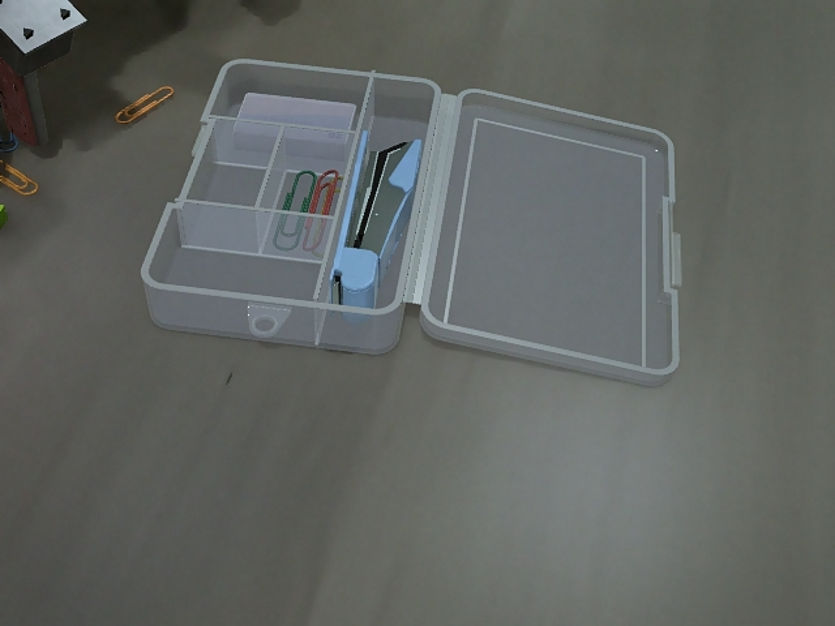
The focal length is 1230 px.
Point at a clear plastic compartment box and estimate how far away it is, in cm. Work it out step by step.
Location: (569, 249)
Edges: (181, 189), (680, 249)
Size in pixels = sqrt((680 - 181)^2 + (249 - 189)^2) = 503 px
Real size ≈ 20.2 cm
Distance = focal length * real size / size in pixels = 1230 * 20.2 / 503 = 49.4 cm
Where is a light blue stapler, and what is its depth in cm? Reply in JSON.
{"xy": [388, 175], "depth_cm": 50.2}
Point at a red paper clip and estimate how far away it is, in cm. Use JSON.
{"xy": [315, 204], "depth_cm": 50.9}
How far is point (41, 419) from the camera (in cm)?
43.4
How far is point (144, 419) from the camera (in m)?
0.436
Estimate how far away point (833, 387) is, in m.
0.459
